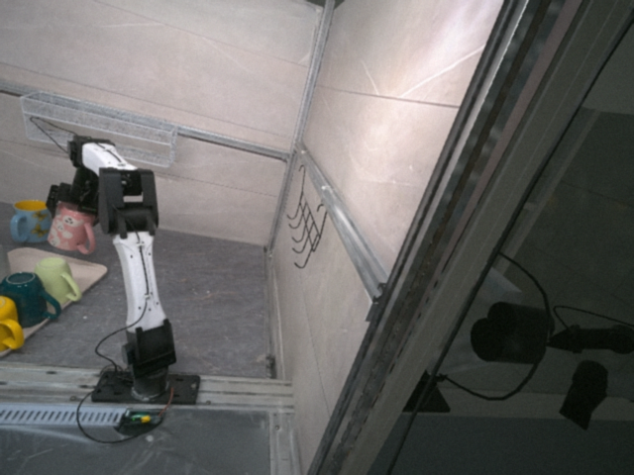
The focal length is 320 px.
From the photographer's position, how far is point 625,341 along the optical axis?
890 millimetres

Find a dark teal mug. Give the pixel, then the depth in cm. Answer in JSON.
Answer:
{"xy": [27, 301], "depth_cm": 71.1}

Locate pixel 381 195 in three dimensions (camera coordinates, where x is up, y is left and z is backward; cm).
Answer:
(6.6, -10.2, -49.8)

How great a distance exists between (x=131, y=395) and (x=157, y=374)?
74 mm

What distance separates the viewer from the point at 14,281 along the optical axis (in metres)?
0.71

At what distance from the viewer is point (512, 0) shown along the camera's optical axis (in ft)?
0.81

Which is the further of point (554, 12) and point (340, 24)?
point (340, 24)

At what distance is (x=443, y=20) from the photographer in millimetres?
415

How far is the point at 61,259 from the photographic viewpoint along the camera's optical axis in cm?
81.9

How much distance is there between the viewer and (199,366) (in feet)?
2.54

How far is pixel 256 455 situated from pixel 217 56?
1183 millimetres

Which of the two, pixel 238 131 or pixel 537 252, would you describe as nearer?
pixel 238 131

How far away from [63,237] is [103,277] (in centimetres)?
16.4

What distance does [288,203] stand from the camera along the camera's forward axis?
1327mm

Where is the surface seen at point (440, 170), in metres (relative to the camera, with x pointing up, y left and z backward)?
(0.063, -0.117, -0.302)

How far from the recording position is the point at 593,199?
4.461 ft

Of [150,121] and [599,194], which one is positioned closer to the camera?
[150,121]

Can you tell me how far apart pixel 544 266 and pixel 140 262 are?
1690 mm

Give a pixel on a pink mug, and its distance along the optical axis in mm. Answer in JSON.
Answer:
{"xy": [70, 231], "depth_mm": 857}

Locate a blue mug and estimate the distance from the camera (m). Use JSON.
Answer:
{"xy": [30, 229], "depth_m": 0.984}
